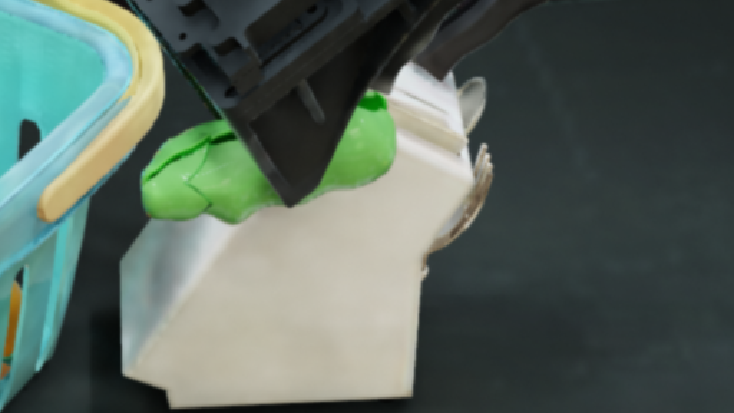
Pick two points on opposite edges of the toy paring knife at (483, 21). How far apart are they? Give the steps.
True size ~ 1.6 cm
Opposite edges: (468, 1), (495, 37)
Size in the image = sqrt((495 - 468)**2 + (37 - 1)**2) = 45 px
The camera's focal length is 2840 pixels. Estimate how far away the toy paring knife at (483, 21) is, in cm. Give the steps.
Distance = focal length * true size / size in the image = 2840 * 1.6 / 45 = 101.0 cm
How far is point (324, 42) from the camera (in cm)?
81.9
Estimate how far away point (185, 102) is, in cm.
121.9
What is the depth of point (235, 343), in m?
1.029
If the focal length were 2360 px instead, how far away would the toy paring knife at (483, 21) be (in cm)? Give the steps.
Distance = focal length * true size / size in the image = 2360 * 1.6 / 45 = 83.9 cm
